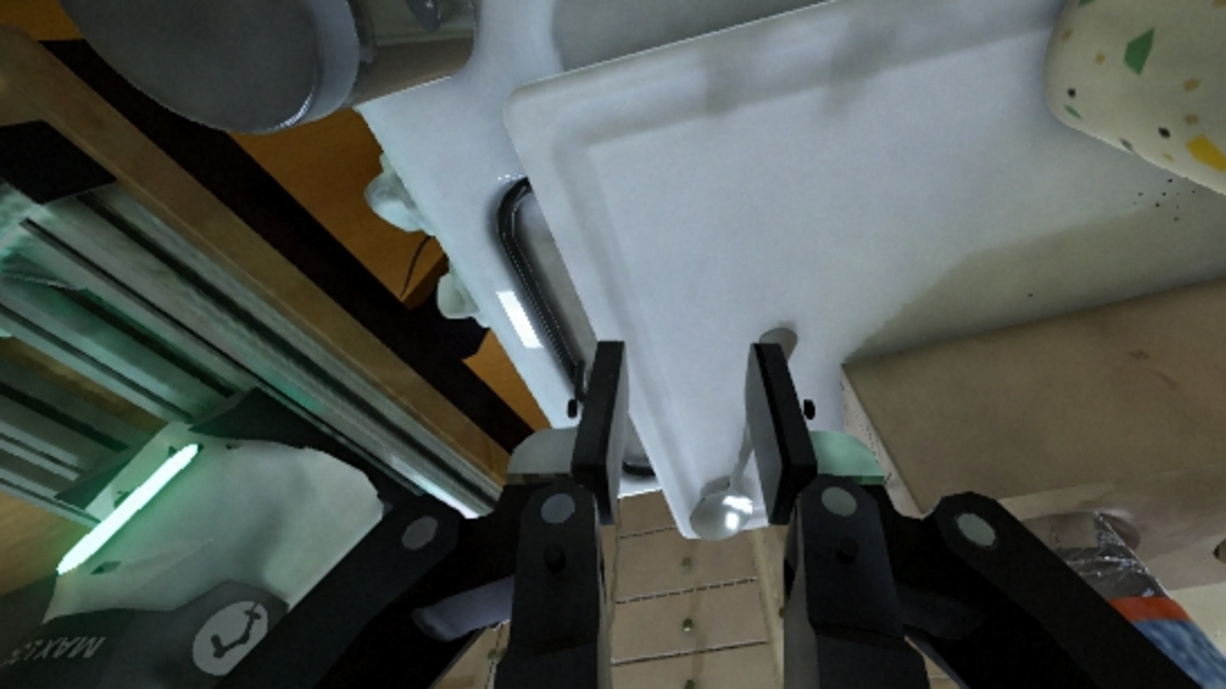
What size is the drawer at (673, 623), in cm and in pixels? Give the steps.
Real size ≈ 46.6 cm
Opposite edges: (613, 632), (763, 610)
Apparent size = √((763 − 613)² + (632 − 610)²) = 152 px
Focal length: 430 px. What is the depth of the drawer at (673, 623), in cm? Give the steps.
Distance = focal length × real size / apparent size = 430 × 46.6 / 152 = 131.8 cm
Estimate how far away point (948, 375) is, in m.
0.188
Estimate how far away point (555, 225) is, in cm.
16.3
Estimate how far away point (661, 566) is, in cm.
144.2
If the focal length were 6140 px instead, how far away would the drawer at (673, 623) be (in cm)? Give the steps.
Distance = focal length × real size / apparent size = 6140 × 46.6 / 152 = 1882.4 cm
